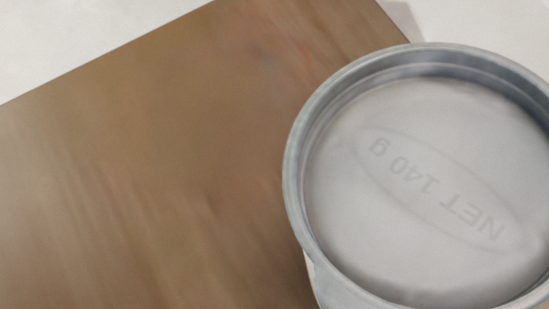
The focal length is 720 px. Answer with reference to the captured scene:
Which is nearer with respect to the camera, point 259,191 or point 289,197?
point 289,197

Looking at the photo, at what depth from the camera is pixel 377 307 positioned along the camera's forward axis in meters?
0.139

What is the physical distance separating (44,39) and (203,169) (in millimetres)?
1022

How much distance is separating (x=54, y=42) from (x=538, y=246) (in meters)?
1.105

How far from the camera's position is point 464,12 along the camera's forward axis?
1.111m

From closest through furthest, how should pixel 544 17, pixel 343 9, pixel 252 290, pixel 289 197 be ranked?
pixel 289 197
pixel 252 290
pixel 343 9
pixel 544 17

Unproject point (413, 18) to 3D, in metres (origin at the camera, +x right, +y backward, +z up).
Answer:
(0.217, -1.113, 0.212)

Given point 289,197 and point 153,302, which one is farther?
point 153,302

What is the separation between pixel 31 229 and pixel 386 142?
0.114m

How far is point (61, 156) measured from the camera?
0.227 meters

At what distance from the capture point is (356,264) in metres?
0.152

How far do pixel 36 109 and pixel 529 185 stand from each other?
15.7cm

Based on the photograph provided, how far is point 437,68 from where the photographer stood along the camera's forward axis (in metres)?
0.168

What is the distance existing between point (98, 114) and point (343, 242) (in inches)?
4.35

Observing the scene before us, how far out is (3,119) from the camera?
23.6 cm

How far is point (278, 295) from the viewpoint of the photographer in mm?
200

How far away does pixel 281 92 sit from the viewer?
0.753ft

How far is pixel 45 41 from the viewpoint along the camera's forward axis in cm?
115.9

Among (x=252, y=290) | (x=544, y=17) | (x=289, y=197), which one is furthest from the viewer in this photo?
(x=544, y=17)

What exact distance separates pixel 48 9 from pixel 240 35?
103.7cm

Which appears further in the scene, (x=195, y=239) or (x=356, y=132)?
(x=195, y=239)

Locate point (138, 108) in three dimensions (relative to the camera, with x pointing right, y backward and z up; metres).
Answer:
(-0.044, -0.232, 0.015)

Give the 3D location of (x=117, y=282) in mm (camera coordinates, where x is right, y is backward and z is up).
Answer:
(-45, -206, -36)
